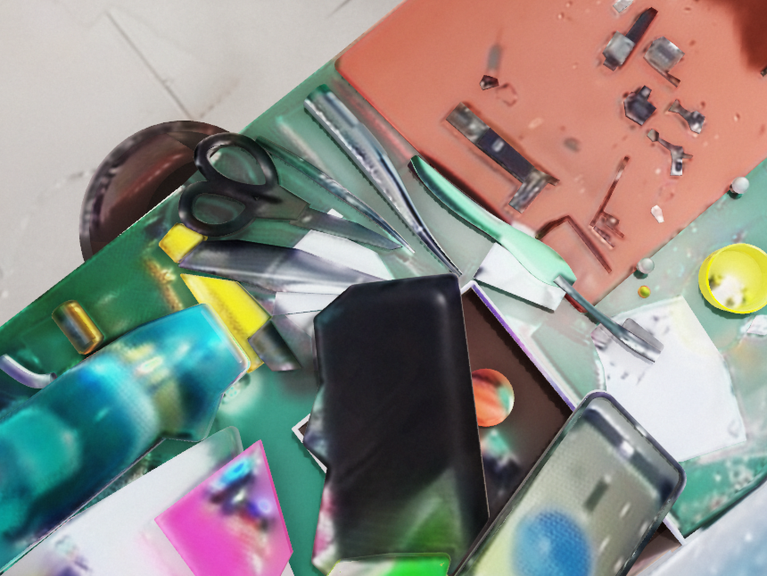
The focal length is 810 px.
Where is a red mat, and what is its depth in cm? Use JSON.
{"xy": [565, 33], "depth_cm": 51.0}
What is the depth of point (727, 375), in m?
0.490
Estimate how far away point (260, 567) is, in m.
0.479
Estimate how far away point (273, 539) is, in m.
0.480
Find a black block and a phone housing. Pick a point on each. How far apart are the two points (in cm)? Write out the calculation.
Black block: pixel (395, 396), depth ≈ 45.6 cm
Phone housing: pixel (615, 466), depth ≈ 44.8 cm
Difference across the image ≈ 12.8 cm
Depth difference = 45.6 - 44.8 = 0.8 cm
Distance = √(difference across the image² + depth difference²) = √(12.8² + 0.8²) = 12.8 cm
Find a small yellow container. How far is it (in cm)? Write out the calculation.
Location: (751, 271)
Edge pixels: (738, 243), (738, 313)
Size in the image = 313 - 243 = 70 px
Real size ≈ 4.0 cm
Depth = focal length · real size / size in the image = 810 · 4.0 / 70 = 46.3 cm
